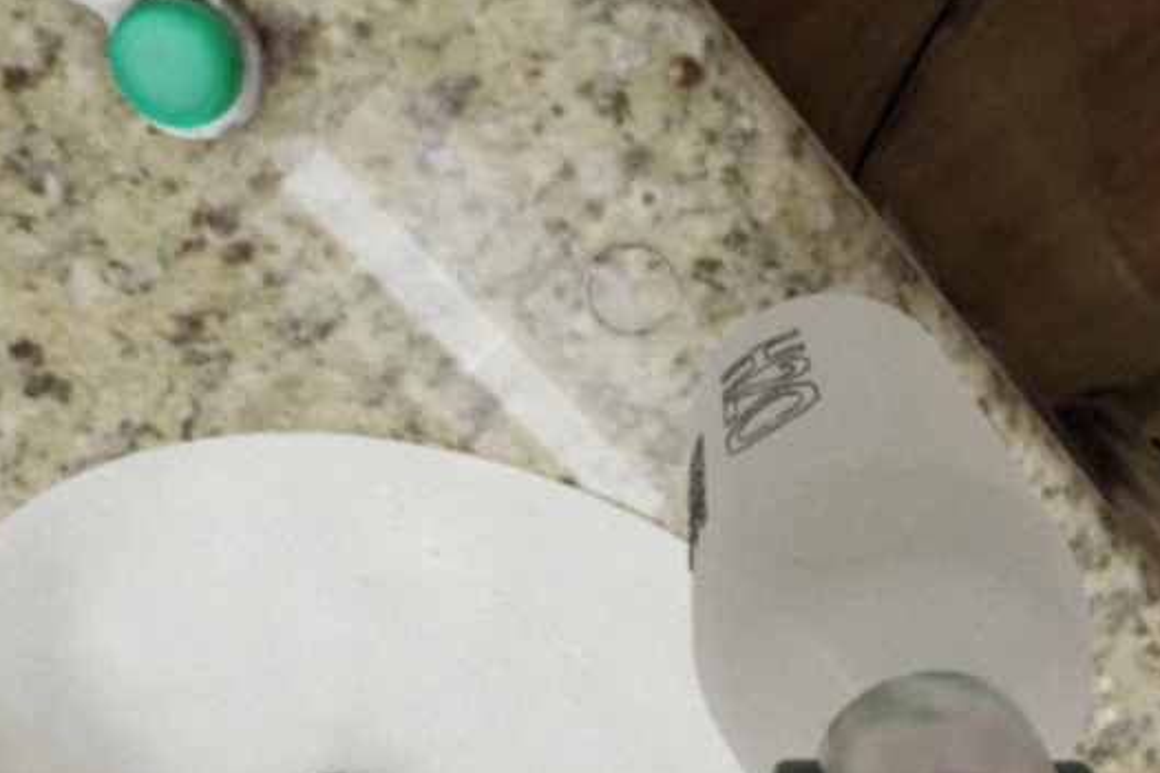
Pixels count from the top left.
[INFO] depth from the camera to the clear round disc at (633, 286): 33.6cm
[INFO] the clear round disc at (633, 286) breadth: 2.7cm
